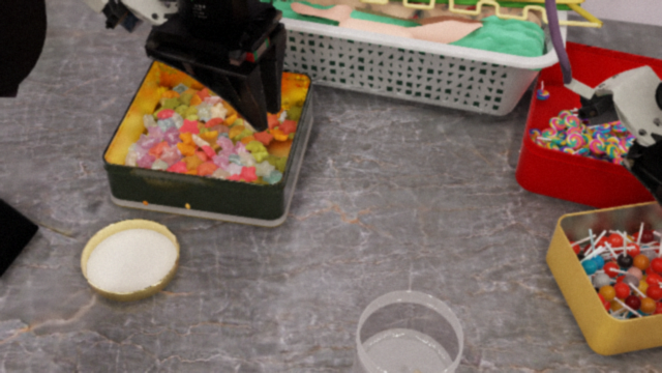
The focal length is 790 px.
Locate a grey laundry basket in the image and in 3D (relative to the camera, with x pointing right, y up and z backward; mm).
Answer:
[520,72], at (187, 113, -781)

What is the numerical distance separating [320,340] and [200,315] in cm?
10.5

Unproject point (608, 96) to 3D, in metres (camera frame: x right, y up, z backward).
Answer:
(0.220, 0.071, -0.628)

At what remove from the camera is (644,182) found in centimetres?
62.3

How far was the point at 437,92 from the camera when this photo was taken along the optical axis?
0.844 metres

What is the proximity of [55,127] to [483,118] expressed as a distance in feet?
1.504

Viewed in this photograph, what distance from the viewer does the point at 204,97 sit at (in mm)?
849

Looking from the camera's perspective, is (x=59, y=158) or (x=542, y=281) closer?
(x=542, y=281)

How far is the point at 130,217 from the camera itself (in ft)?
2.462

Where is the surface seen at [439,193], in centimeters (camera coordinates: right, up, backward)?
(10.7, -0.7, -78.2)

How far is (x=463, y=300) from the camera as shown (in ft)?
2.270

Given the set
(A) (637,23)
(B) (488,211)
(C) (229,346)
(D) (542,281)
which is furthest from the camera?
(A) (637,23)

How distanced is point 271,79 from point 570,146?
1.043 feet

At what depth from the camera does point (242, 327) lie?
66.7cm

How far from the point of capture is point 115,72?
0.903m

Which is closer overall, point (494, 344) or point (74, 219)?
point (494, 344)

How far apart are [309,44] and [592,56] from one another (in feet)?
1.019

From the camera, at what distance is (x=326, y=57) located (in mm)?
836
